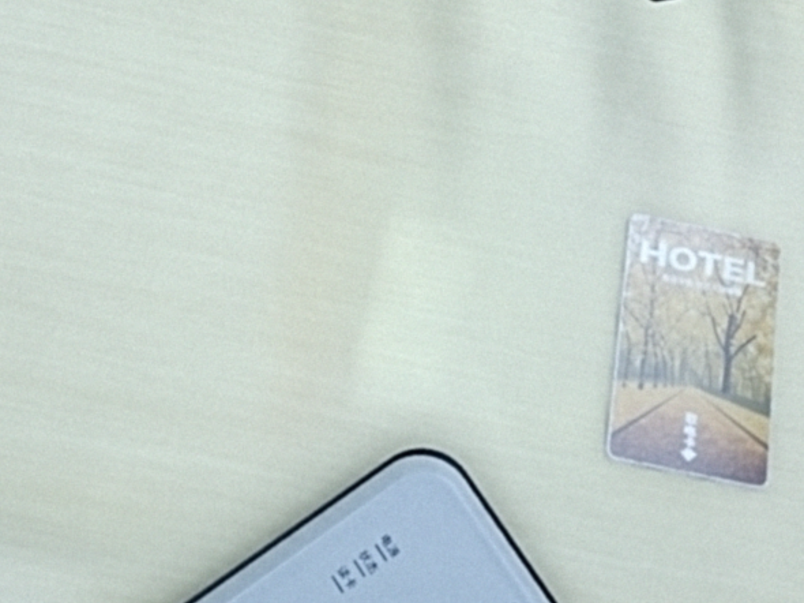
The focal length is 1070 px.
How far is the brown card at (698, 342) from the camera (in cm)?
36.8
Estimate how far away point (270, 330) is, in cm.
35.5
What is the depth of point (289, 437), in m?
0.35
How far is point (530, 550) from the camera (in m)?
0.34
